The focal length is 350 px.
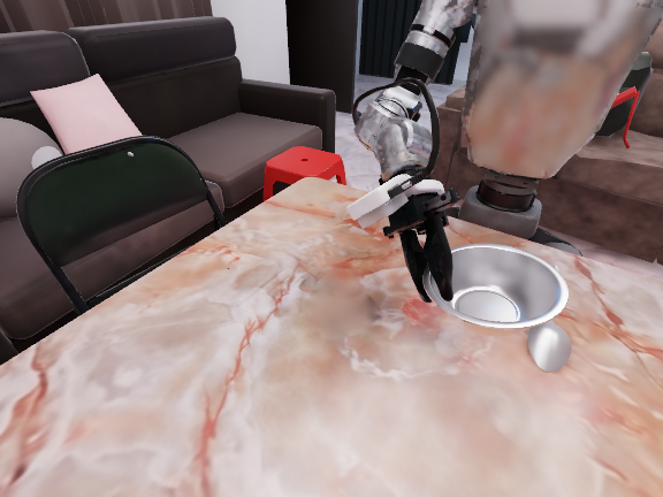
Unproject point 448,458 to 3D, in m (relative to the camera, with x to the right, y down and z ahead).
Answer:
(0.100, 0.181, 0.304)

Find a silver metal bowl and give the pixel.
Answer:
(490, 300)

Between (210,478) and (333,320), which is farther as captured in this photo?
(333,320)

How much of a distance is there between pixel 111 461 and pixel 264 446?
130 mm

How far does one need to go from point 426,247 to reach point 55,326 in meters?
1.237

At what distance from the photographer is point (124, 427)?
0.315 m

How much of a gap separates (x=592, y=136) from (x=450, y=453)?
475 millimetres

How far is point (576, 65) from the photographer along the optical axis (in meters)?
0.447

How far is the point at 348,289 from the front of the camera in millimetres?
467

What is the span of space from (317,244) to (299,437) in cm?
29.3

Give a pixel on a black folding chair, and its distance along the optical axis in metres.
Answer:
[158,171], 0.931 metres

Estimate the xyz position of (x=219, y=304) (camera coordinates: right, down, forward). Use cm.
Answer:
(-14.4, 7.1, 43.9)

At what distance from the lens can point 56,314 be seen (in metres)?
1.033

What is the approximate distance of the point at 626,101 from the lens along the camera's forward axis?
154.6 cm

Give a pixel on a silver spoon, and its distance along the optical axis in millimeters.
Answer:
[549,337], 395 millimeters

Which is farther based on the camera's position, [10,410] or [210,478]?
[10,410]

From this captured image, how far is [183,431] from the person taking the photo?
313mm

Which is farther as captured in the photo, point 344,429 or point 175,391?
point 175,391

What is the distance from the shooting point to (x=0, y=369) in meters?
0.358

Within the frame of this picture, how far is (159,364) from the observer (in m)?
0.368
